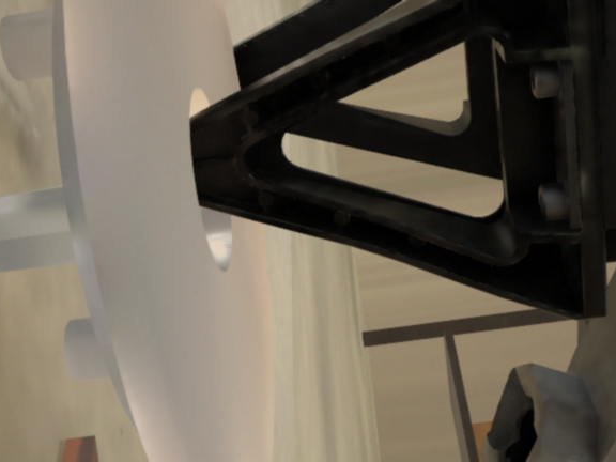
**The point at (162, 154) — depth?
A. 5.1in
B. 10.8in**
A

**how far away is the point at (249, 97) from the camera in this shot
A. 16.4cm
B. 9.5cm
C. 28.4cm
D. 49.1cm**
A

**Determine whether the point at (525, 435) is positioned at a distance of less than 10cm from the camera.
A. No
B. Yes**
A

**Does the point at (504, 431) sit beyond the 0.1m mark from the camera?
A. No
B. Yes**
B

